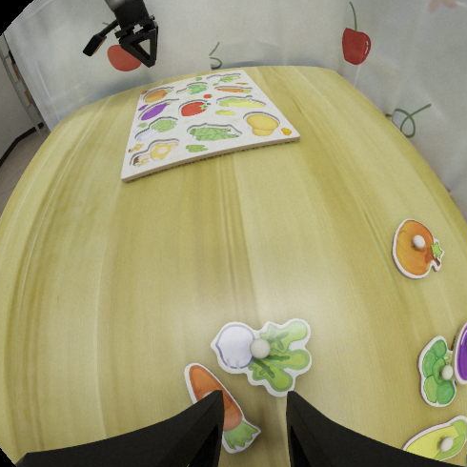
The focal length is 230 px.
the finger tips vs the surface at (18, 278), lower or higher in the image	lower
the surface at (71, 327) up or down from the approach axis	down
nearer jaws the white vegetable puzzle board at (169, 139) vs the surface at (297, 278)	surface at (297, 278)
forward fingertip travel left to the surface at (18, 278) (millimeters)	88
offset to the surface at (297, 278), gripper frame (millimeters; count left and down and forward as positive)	[-31, -34, 101]
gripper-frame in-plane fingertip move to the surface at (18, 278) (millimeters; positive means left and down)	[296, -18]
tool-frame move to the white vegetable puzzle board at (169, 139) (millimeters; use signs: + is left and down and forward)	[119, -196, 190]
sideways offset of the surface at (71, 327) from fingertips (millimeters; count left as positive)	169
